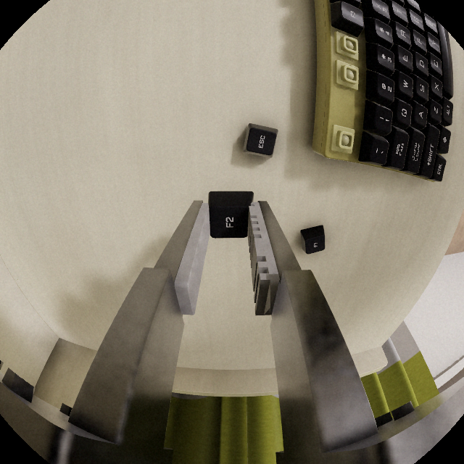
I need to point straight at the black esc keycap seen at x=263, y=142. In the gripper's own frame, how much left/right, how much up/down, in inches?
0.7 right; 1.0 up
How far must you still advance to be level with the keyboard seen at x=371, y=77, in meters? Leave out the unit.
0.028
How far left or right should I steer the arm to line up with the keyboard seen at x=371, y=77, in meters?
0.075 right
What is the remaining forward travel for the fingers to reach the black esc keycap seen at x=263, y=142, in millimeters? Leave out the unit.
42
